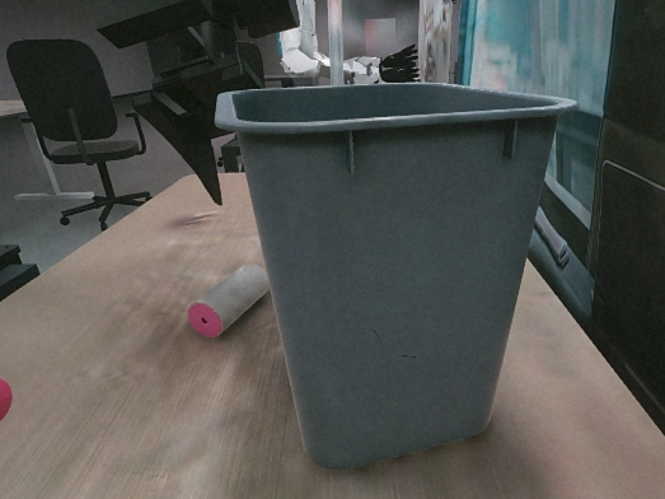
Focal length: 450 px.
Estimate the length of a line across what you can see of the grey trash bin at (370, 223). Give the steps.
Physical size ≈ 32.3 cm
Opposite edges: (395, 82), (412, 451)
Size in pixels = √((412 − 395)² + (451 − 82)²) = 369 px
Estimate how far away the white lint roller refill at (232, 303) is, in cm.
49.7
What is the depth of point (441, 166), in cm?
22.7
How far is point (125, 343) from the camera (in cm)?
47.3
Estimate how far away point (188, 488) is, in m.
0.313
